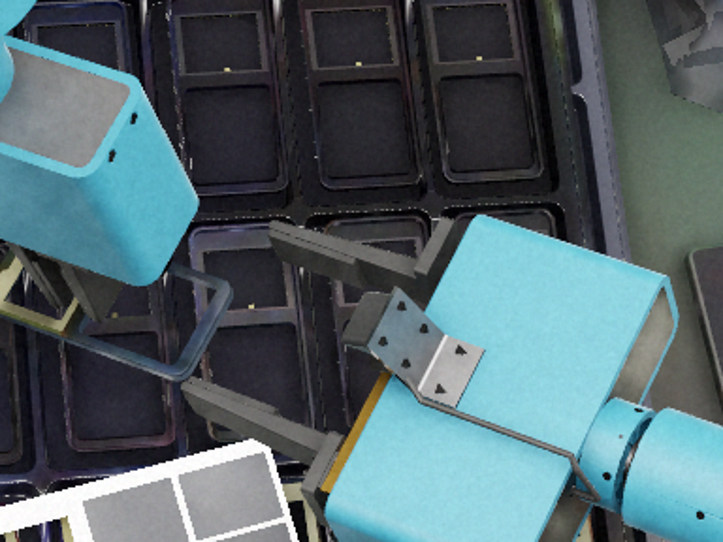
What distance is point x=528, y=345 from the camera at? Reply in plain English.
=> Point x=528, y=345 lies at roughly 3.5 ft from the camera.
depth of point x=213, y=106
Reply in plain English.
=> The camera's distance to point x=213, y=106 comes out to 4.3 ft.
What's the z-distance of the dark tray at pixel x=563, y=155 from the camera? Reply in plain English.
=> From where the picture was taken, the dark tray at pixel x=563, y=155 is about 4.3 ft away.
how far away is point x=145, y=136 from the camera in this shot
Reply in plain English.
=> The camera is separated from point x=145, y=136 by 3.3 ft.
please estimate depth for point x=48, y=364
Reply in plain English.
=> Point x=48, y=364 sits 4.1 ft from the camera.
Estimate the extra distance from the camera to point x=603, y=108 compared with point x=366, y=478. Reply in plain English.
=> The additional distance from the camera to point x=603, y=108, beyond point x=366, y=478, is 0.9 ft.
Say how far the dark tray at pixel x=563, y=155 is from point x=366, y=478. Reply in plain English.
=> From the dark tray at pixel x=563, y=155 to point x=366, y=478 it is 1.0 ft.
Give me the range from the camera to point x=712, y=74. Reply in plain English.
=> In camera coordinates, point x=712, y=74 has a depth of 4.5 ft.
